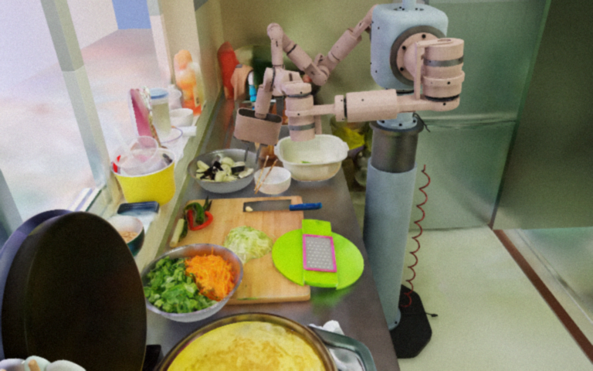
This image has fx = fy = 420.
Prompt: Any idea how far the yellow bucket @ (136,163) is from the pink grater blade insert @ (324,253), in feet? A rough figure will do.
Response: Approx. 2 ft

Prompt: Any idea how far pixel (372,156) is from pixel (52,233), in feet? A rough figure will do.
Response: Approx. 4 ft

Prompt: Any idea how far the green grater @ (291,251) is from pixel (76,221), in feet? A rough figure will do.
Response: Approx. 2 ft

